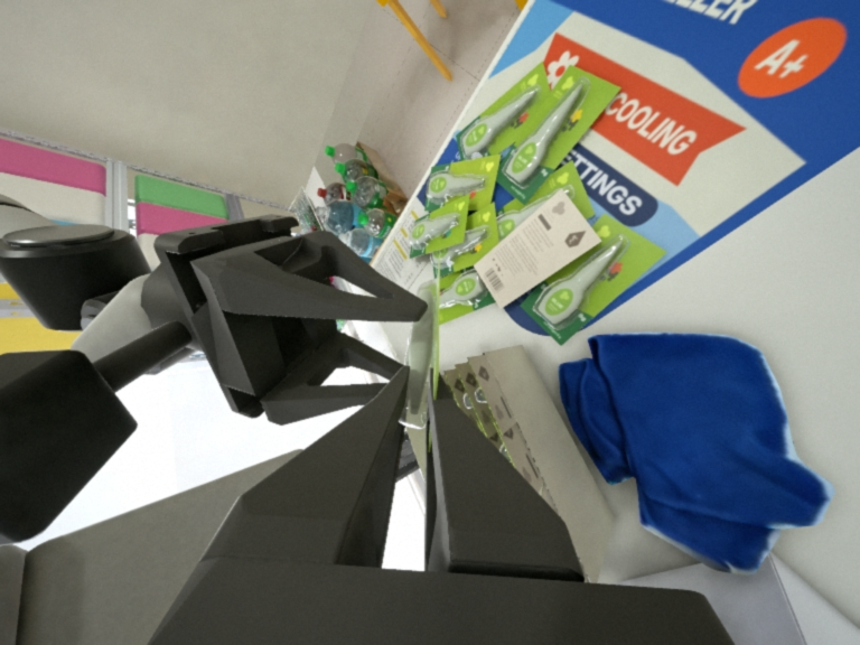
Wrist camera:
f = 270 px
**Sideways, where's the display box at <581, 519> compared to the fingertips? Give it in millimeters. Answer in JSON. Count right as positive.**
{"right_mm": 124}

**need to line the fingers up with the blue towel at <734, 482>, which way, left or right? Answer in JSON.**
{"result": "right"}

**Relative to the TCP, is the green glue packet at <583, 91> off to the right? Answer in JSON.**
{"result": true}

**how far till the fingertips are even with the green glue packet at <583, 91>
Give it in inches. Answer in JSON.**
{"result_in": 9.0}

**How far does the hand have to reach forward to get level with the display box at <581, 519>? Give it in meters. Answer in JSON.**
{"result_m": 0.019}

